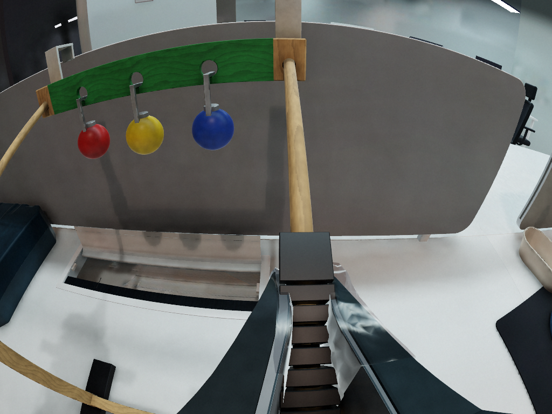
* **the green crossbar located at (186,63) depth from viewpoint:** 15.7cm
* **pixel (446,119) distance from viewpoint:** 28.1cm
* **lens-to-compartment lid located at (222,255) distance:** 40.1cm
